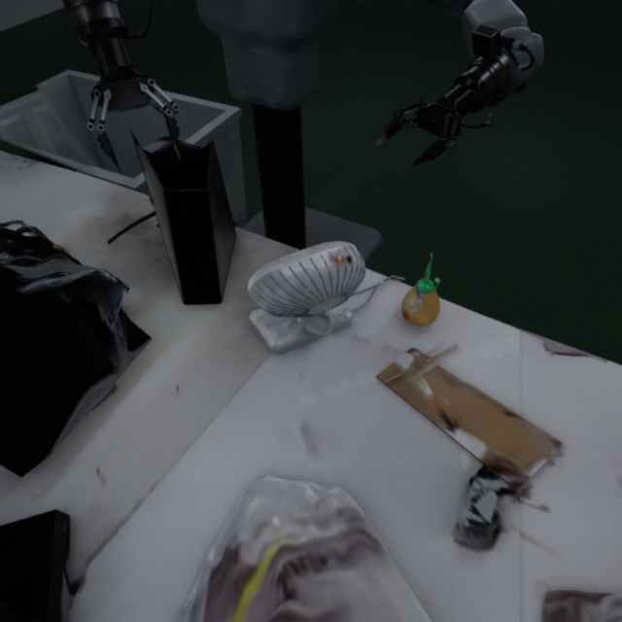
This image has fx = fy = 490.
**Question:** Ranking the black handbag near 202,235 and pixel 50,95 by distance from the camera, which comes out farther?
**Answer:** Pixel 50,95.

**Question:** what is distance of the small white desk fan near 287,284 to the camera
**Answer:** 24.8 inches.

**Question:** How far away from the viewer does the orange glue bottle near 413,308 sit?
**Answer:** 30.4 inches.

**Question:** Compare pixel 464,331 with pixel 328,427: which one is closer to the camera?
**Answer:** Pixel 328,427.

